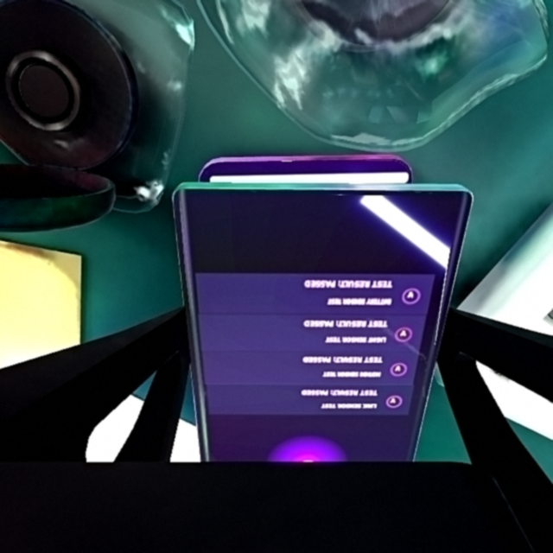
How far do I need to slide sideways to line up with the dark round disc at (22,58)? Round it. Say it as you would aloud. left nine centimetres
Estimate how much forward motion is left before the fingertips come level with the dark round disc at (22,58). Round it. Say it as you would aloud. four centimetres
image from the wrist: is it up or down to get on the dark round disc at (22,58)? up
